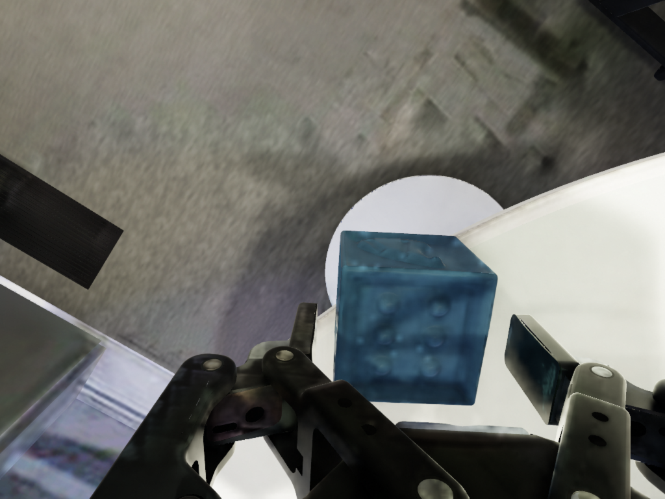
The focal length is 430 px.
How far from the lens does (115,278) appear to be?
4.414 feet

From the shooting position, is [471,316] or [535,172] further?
[535,172]

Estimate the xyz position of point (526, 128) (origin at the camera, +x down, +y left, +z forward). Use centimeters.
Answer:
(-34.1, -54.6, 120.7)

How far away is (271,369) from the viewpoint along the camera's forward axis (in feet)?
0.36

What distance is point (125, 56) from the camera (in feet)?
3.81

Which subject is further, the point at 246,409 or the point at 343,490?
the point at 246,409

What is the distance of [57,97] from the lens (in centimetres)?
119.2

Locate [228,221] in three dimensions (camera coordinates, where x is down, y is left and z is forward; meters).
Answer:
(-0.085, 0.312, 1.290)

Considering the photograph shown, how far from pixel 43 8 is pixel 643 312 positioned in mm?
1456

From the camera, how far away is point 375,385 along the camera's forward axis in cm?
16.5

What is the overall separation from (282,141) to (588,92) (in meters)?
0.85

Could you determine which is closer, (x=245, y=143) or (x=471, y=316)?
(x=471, y=316)

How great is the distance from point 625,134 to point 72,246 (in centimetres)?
165.8

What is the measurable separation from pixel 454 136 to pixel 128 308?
1135 mm

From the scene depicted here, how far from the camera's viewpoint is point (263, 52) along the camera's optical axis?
3.792 ft

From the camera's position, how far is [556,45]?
45.13 inches

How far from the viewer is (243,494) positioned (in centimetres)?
24.5
